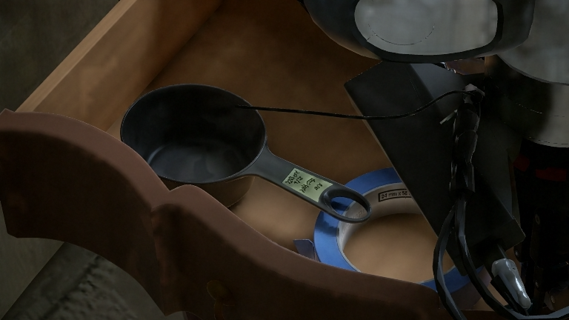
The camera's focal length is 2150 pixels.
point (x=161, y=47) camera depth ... 4.6 feet
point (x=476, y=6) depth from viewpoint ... 3.3 feet
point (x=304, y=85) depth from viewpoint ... 4.6 feet
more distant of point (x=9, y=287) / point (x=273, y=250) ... point (x=9, y=287)
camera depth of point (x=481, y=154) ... 3.6 feet
